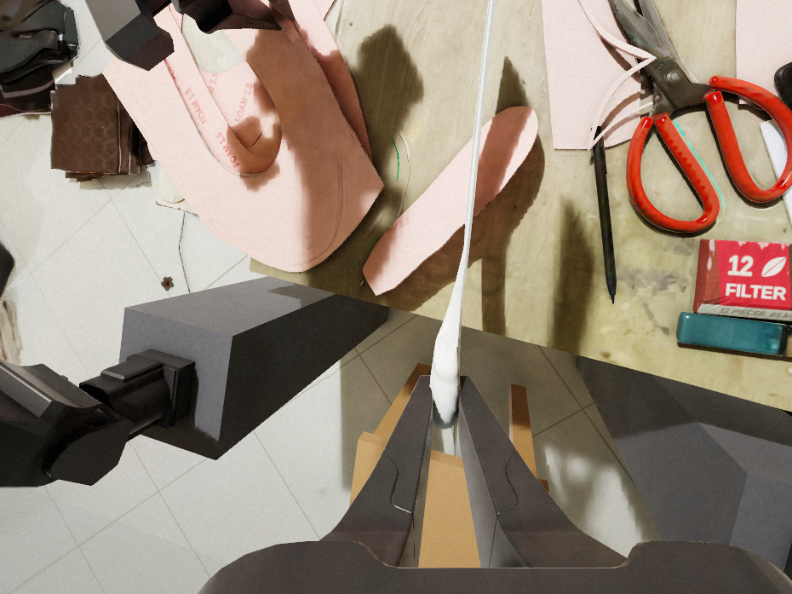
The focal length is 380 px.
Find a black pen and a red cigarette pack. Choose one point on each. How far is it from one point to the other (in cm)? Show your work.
Black pen: at (604, 216), depth ≈ 30.5 cm
Red cigarette pack: at (731, 285), depth ≈ 28.2 cm
Offset across the image ≈ 10.0 cm
Depth offset = 30.5 - 28.2 = 2.3 cm
Total distance = √(offset across the image² + depth offset²) = √(10.0² + 2.3²) = 10.3 cm
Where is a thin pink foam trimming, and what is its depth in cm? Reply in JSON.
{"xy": [635, 51], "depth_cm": 28.4}
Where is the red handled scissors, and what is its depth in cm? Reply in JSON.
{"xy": [672, 84], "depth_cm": 29.0}
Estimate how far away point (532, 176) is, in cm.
32.4
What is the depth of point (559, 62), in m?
0.313
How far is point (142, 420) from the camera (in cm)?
35.8
